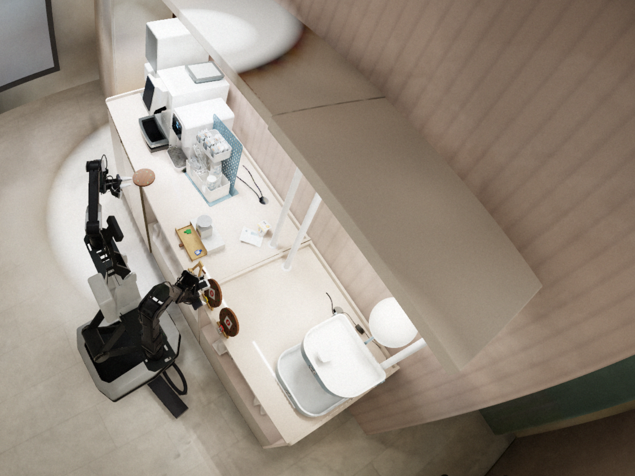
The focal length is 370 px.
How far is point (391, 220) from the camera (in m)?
0.937
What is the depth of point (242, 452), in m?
2.247
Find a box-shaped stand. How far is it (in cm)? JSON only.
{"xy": [201, 240], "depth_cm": 182.4}
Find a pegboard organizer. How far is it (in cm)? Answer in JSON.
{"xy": [201, 180], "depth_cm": 192.7}
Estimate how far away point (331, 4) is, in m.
1.187
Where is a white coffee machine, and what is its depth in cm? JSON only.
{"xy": [201, 88], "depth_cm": 184.3}
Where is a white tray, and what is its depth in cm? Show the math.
Pixel: (363, 374)
Edges: (317, 324), (364, 392)
Size in pixels = sqrt((364 - 317)^2 + (392 - 324)^2) = 83 px
True size ≈ 35.1 cm
Distance = focal length * true size / size in pixels = 370 * 35.1 / 83 = 156.5 cm
